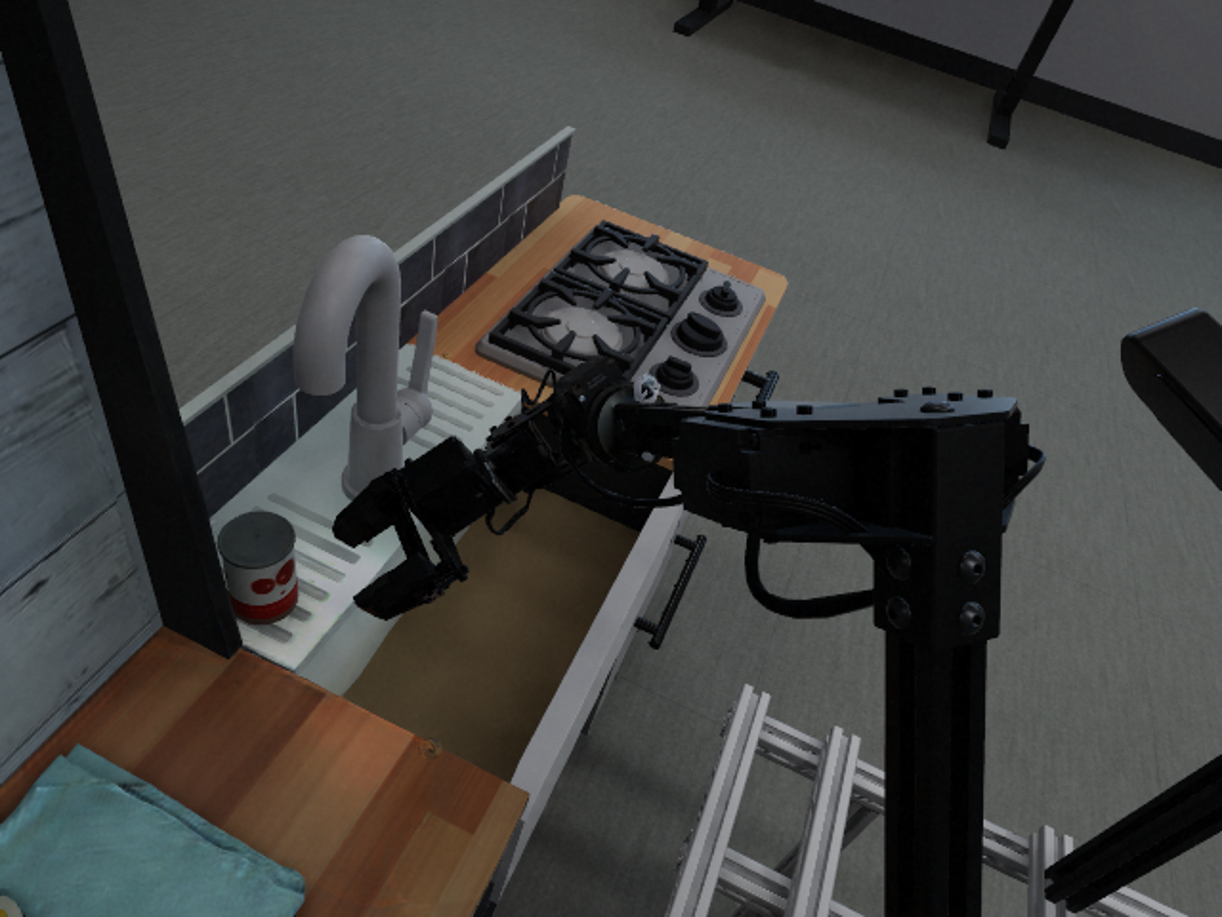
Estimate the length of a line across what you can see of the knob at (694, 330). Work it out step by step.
True size ≈ 4.6 cm
Edges: (679, 323), (721, 344)
Size in the image = √((721 − 679)² + (344 − 323)²) = 47 px
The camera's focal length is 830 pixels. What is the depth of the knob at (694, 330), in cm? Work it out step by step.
Distance = focal length × true size / size in the image = 830 × 4.6 / 47 = 81.2 cm
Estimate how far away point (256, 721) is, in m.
0.479
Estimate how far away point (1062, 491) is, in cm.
168.1
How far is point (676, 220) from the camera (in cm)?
217.4
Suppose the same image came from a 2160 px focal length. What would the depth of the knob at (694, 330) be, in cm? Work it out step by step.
Distance = focal length × true size / size in the image = 2160 × 4.6 / 47 = 211.4 cm
